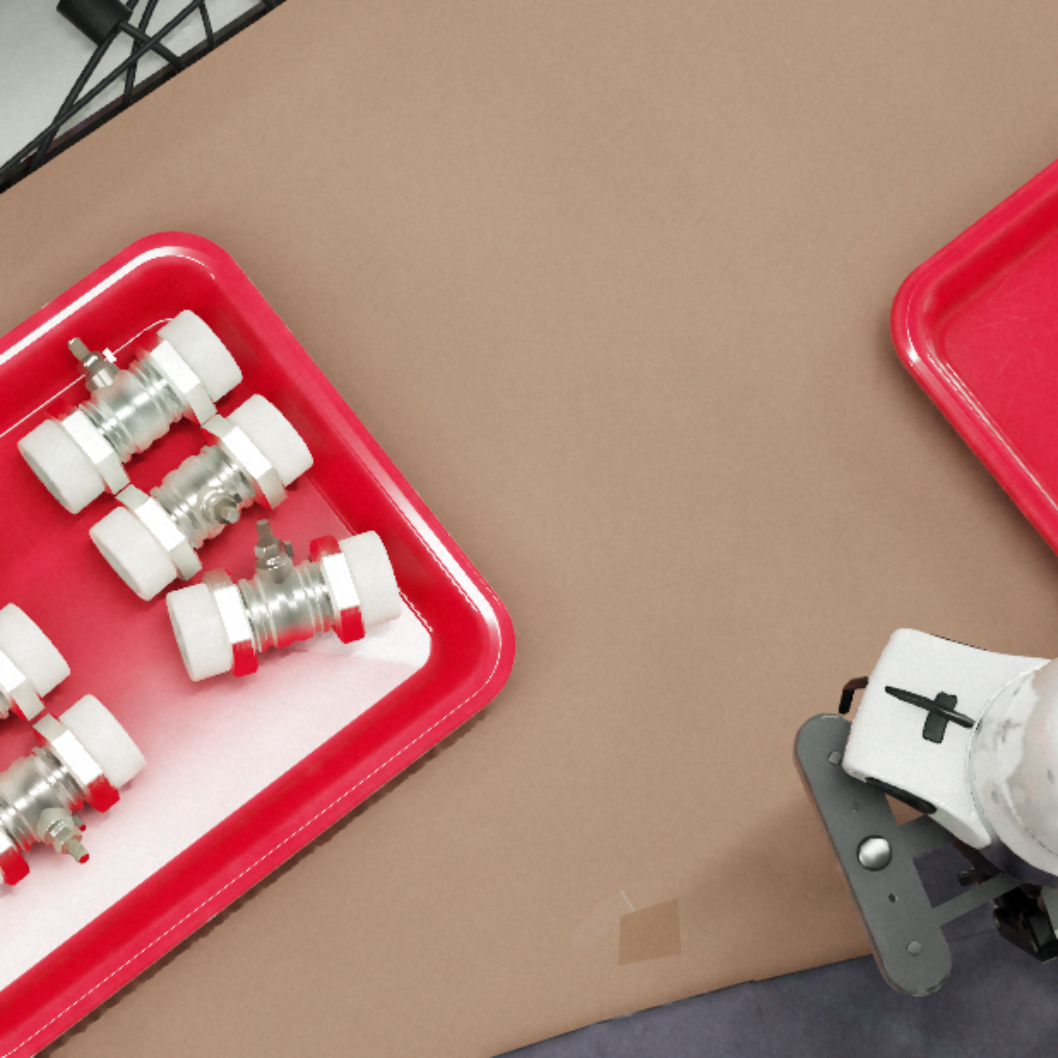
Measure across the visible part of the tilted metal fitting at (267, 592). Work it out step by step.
Physical size ≈ 8.4 cm
Opposite edges: (171, 623), (350, 567)
Apparent size = √((350 - 171)² + (623 - 567)²) = 188 px
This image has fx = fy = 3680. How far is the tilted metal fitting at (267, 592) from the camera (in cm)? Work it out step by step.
Distance from the camera = focal length · physical size / apparent size = 3680 · 8.4 / 188 = 164.4 cm
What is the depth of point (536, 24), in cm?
177.0
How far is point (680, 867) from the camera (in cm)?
170.1
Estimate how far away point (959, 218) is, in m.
1.778
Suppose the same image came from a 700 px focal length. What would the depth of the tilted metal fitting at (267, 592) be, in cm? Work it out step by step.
Distance from the camera = focal length · physical size / apparent size = 700 · 8.4 / 188 = 31.3 cm
